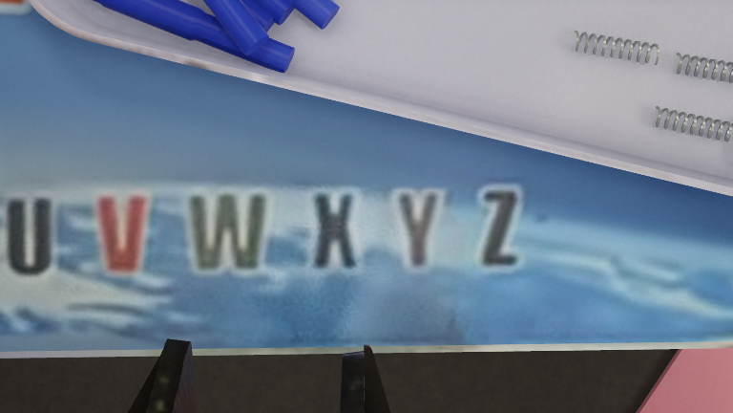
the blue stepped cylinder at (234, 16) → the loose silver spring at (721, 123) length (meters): 0.10
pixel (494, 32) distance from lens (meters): 0.19
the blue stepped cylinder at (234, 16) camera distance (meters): 0.18
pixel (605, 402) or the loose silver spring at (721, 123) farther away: pixel (605, 402)
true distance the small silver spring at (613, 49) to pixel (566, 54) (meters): 0.01
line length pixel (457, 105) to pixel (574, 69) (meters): 0.03
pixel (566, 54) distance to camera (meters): 0.19
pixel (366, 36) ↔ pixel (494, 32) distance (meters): 0.03
